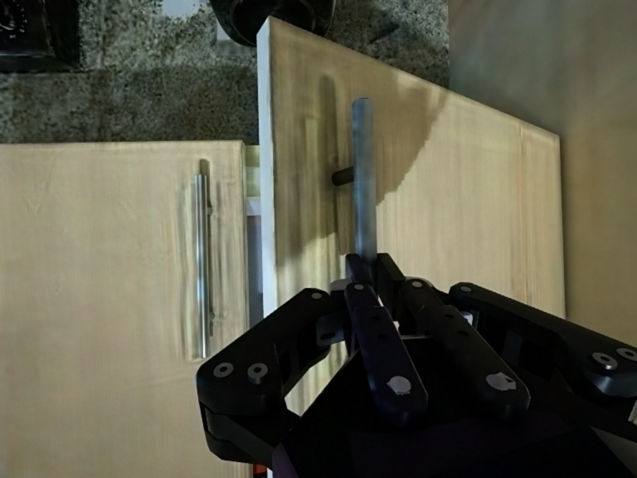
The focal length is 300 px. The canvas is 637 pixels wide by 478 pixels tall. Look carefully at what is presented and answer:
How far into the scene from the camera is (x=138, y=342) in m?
0.367

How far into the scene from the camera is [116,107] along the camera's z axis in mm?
660

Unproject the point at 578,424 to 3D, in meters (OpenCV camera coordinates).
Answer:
(0.059, 0.042, 0.068)

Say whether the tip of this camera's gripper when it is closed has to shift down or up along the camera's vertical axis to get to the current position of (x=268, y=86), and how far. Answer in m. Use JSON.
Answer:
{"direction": "up", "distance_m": 0.104}

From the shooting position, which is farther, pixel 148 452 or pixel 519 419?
pixel 148 452

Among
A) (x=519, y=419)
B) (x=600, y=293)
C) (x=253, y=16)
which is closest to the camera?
(x=519, y=419)

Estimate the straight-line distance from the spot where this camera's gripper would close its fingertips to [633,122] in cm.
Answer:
34.4

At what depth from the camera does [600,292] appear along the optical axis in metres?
0.341

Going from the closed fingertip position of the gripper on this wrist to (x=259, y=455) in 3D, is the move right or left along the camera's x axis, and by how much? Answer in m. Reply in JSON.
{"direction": "left", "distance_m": 0.042}

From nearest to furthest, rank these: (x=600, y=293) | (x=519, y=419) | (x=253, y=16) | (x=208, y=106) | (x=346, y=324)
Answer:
(x=519, y=419) → (x=346, y=324) → (x=600, y=293) → (x=253, y=16) → (x=208, y=106)

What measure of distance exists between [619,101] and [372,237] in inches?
13.90

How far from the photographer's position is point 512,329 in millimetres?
107

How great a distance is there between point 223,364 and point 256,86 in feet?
2.310

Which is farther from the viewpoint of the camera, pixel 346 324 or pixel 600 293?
pixel 600 293

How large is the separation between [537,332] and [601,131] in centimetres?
36.9

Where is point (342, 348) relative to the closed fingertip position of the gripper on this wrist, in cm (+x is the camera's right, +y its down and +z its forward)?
(-1.2, 5.3, 2.0)

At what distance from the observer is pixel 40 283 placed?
364 mm

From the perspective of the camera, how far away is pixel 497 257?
298 mm

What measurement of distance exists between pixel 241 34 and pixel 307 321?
24.40 inches

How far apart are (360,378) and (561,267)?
1.388ft

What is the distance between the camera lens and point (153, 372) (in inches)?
14.44

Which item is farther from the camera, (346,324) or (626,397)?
(346,324)

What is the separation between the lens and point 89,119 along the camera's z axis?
0.658 metres

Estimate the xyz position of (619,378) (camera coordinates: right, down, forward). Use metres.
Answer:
(0.079, 0.037, 0.079)

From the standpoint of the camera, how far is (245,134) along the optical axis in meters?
0.667

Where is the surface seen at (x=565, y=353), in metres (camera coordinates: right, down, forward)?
(0.073, 0.034, 0.089)

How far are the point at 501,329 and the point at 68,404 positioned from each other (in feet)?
1.565
